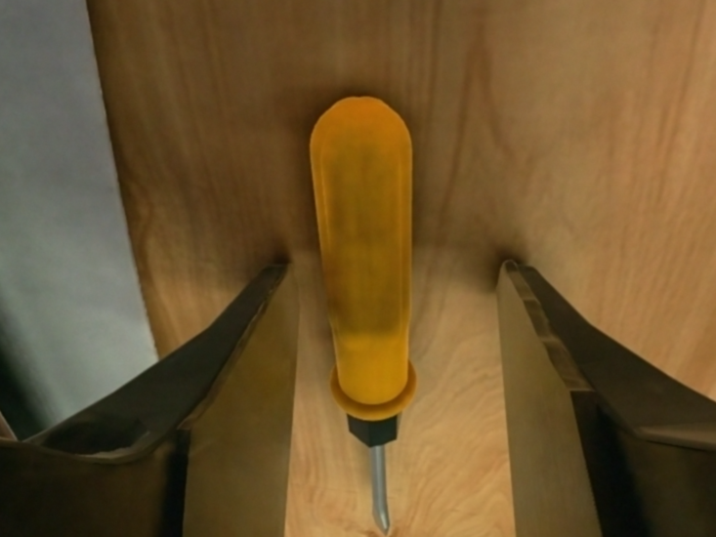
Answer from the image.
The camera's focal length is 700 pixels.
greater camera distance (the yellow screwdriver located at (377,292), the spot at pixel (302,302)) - The spot at pixel (302,302)
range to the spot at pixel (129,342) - 153 mm
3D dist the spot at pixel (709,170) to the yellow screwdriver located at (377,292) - 66 mm
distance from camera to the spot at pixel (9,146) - 119 mm
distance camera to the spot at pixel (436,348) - 167 mm
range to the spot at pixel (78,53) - 105 mm
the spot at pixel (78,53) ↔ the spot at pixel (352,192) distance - 46 mm
